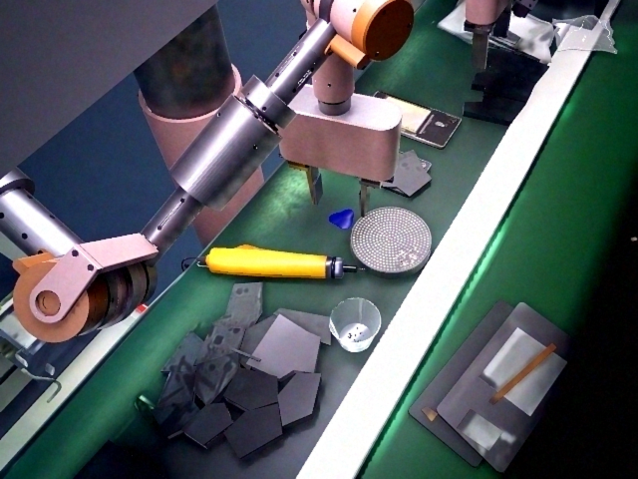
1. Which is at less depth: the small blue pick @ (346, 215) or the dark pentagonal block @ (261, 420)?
Should be the dark pentagonal block.
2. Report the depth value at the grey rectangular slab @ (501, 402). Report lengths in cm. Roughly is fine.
Around 65 cm.
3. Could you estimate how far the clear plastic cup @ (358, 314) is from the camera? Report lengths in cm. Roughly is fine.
Looks like 71 cm.
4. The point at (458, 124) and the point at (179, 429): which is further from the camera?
The point at (458, 124) is farther.
